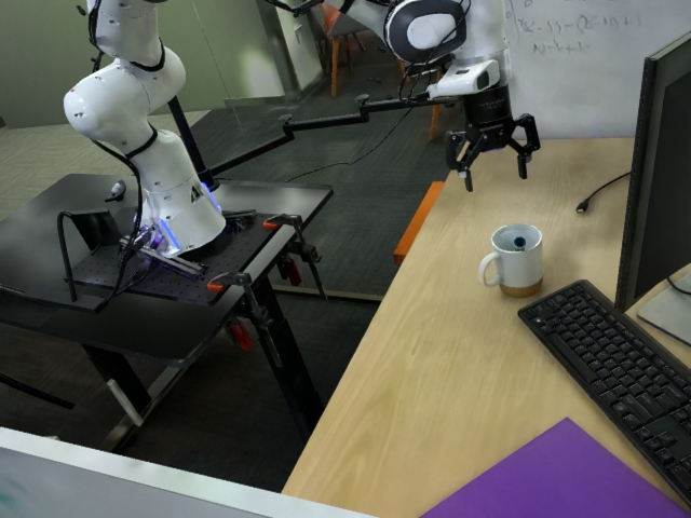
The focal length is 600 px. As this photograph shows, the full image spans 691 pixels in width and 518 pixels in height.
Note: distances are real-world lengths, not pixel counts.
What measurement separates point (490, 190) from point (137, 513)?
1210mm

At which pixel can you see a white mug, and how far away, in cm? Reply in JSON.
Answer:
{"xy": [514, 269], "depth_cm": 105.8}

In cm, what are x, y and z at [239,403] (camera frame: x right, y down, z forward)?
(-38.2, 51.7, 213.8)

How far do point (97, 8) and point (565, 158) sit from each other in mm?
1075

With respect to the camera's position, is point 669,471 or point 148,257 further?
point 148,257

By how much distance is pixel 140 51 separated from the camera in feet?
3.332

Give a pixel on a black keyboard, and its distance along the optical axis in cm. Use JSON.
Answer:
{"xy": [655, 427], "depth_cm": 81.5}

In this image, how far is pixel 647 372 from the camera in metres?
0.879

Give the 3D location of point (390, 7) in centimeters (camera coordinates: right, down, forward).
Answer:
(6.9, -38.7, 91.5)

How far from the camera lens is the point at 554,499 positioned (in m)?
0.782

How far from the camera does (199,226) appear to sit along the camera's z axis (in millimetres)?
1258

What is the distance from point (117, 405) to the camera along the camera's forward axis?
2.280 meters

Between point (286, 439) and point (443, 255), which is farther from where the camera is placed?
point (286, 439)

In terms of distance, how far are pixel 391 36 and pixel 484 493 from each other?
2.173 feet

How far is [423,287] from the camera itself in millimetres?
1194

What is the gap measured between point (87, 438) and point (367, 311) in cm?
113.8

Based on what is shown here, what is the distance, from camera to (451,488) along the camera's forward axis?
2.743ft

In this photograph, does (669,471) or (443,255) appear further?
(443,255)

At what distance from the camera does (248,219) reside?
4.504ft
